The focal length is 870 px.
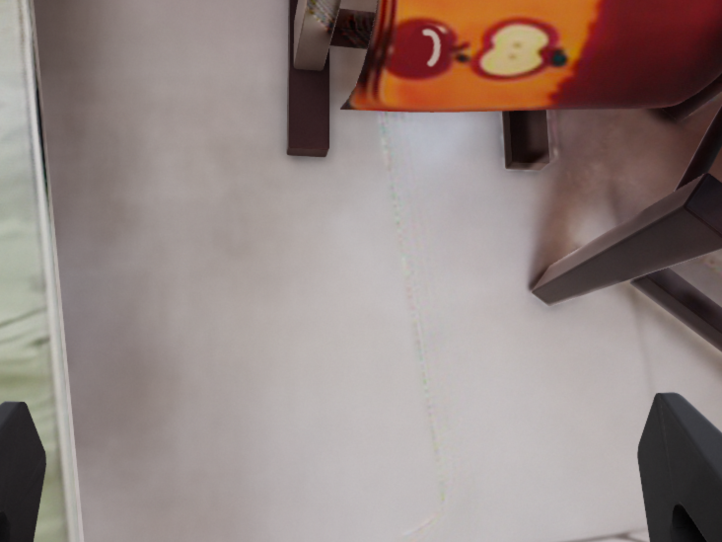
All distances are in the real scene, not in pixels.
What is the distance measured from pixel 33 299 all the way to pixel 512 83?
1.392ft

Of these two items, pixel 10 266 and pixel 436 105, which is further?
pixel 436 105

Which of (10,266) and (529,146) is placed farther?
(529,146)

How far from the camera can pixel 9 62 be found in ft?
1.566

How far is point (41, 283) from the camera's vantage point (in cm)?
45.5

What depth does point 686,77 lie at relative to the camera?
749mm

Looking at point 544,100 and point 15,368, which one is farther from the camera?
point 544,100

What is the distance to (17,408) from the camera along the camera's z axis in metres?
0.121

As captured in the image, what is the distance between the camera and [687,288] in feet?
2.733

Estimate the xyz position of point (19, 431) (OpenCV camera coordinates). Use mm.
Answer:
(-48, 22, 121)

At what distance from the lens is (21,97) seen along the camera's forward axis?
474 mm

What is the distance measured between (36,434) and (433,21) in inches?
22.13

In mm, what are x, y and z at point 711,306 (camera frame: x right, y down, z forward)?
(337, 34, 834)

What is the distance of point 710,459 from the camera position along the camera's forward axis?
0.338 ft

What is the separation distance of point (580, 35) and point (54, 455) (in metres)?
0.485

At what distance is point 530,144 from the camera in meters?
1.029

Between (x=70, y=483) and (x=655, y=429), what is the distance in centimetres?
37.6
